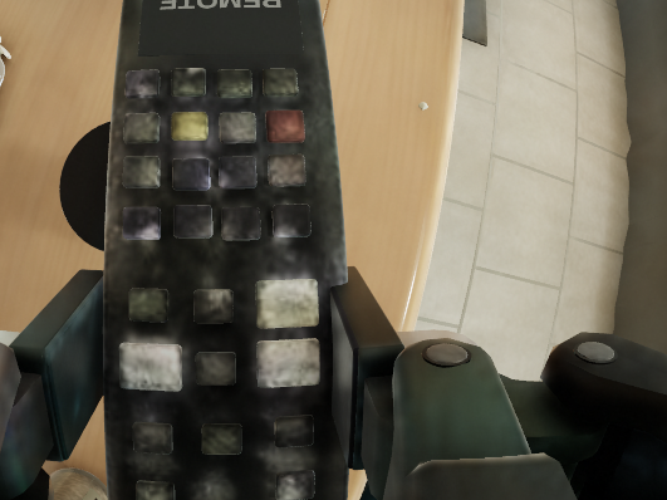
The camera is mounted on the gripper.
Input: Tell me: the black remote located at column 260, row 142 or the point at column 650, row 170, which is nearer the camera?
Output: The black remote located at column 260, row 142
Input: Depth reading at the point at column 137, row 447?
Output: 7.0 cm
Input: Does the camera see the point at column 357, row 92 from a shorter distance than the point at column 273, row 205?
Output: No
